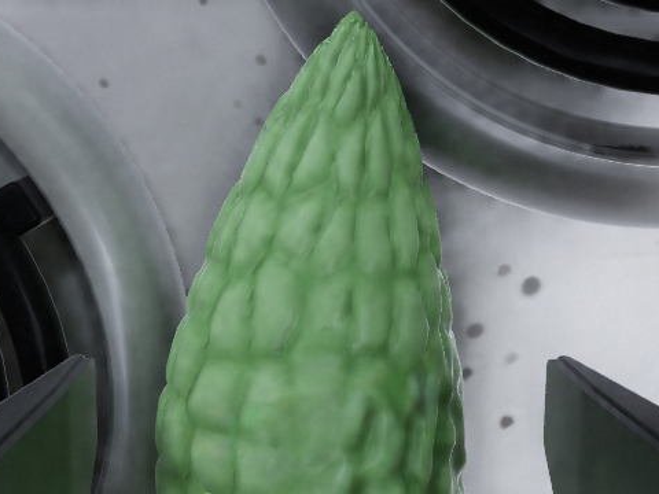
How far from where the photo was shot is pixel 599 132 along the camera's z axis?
0.411ft

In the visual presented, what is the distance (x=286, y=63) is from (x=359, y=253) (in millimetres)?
40

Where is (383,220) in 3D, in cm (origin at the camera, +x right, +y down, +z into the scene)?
(0.6, -0.3, 10.6)

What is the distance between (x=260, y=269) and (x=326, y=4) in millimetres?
38

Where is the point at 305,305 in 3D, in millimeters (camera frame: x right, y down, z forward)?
(-3, 7, 103)

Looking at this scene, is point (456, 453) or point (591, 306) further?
point (591, 306)

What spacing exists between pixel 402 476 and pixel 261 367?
21mm

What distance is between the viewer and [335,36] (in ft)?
0.366

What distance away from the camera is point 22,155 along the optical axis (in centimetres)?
12.4

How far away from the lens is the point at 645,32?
0.404 ft

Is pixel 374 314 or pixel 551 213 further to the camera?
pixel 551 213

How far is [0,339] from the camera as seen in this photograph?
0.448 ft

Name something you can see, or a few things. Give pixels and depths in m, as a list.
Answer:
- green toy vegetable (368,345): 0.104 m

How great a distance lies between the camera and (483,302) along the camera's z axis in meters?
0.138

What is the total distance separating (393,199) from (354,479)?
0.033 m

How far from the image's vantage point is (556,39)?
112 millimetres

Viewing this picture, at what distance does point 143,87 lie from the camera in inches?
5.23
